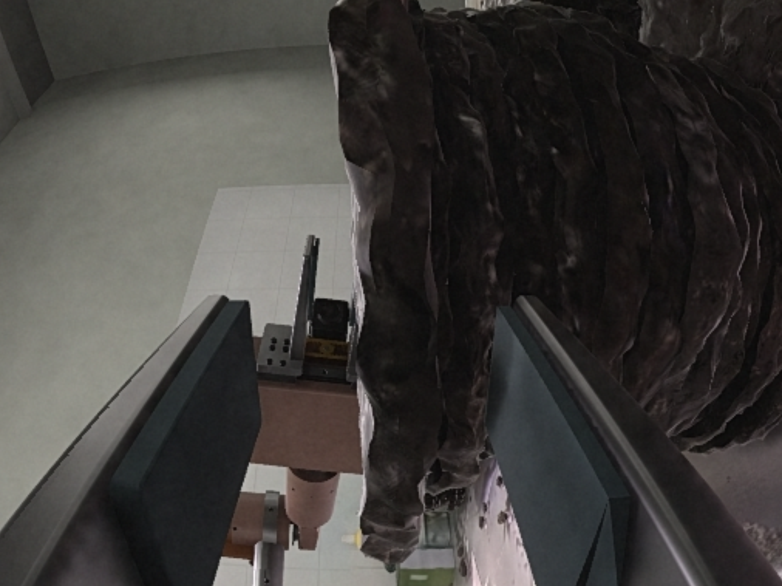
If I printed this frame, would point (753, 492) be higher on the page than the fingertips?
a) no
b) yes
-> a
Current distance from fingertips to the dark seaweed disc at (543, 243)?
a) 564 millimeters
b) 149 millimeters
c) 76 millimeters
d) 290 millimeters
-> c
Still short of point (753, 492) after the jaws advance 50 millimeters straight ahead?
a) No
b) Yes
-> b
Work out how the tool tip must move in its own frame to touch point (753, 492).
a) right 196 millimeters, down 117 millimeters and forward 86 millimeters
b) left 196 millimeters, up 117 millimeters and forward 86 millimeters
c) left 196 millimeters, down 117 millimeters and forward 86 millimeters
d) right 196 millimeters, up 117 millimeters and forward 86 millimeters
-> a
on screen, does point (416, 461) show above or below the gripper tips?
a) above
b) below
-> b
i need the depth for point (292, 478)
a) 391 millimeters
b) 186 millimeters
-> a
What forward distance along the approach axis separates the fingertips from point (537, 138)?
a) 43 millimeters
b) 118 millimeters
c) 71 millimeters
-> c
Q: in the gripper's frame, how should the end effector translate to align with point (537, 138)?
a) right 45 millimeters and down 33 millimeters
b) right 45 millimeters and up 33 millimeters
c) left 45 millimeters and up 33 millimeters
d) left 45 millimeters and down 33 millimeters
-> b
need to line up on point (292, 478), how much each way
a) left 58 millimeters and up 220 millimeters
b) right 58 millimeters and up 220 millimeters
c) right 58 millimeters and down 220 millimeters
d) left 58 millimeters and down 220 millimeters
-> d
